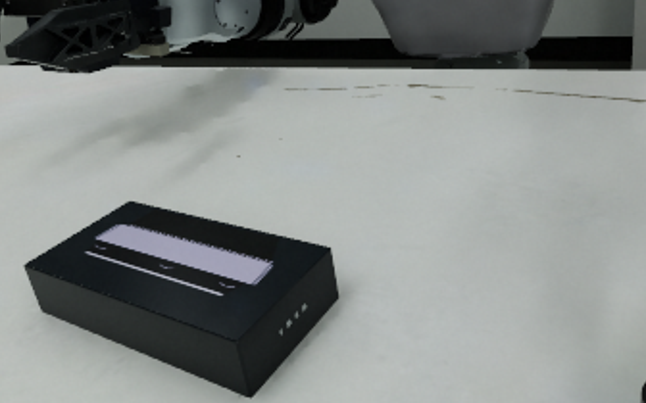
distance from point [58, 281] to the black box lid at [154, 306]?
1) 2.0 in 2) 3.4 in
1
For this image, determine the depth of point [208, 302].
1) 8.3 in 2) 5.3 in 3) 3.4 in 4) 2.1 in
1
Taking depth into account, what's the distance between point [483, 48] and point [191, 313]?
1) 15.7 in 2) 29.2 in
1
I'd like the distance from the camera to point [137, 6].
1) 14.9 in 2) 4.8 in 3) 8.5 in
1
